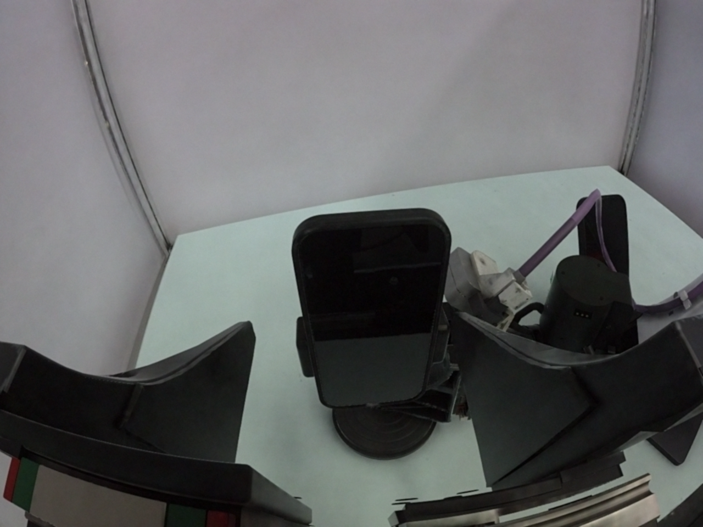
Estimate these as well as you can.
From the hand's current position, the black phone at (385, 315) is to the right.
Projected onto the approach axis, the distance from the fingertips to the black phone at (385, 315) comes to 1 inch.
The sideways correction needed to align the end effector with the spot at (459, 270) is 3 inches to the right.
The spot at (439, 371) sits 6 inches from the gripper's fingertips.
